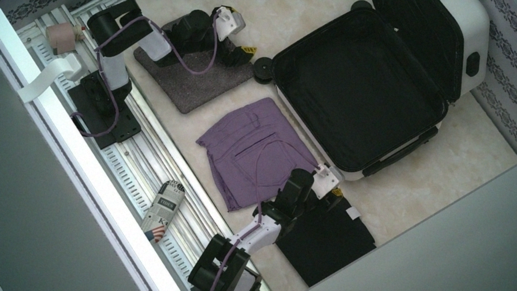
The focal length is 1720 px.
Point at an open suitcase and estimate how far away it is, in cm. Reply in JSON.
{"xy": [347, 94], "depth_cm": 429.8}
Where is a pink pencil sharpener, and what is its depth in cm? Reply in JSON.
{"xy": [57, 39], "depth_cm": 430.3}
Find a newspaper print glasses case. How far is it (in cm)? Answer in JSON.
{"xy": [151, 223], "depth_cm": 414.5}
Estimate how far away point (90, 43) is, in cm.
440.4
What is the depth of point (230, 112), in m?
4.295
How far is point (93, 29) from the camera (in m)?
3.945
